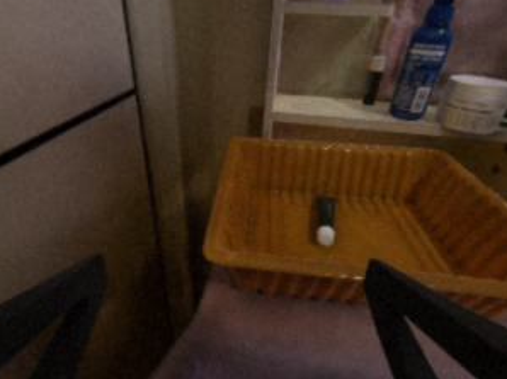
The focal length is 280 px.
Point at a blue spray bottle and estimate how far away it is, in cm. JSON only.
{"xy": [415, 70], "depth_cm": 32.4}
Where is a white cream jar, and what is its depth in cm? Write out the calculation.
Position in the image: (475, 113)
Edge pixels: (470, 132), (475, 97)
Apparent size = sqrt((475 - 470)**2 + (132 - 97)**2) = 35 px
True size ~ 3.9 cm
Depth = focal length * true size / apparent size = 280 * 3.9 / 35 = 31.2 cm
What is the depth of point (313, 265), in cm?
18.7
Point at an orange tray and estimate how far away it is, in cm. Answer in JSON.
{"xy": [273, 226], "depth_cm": 31.1}
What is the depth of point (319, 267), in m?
0.186
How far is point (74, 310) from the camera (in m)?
0.093
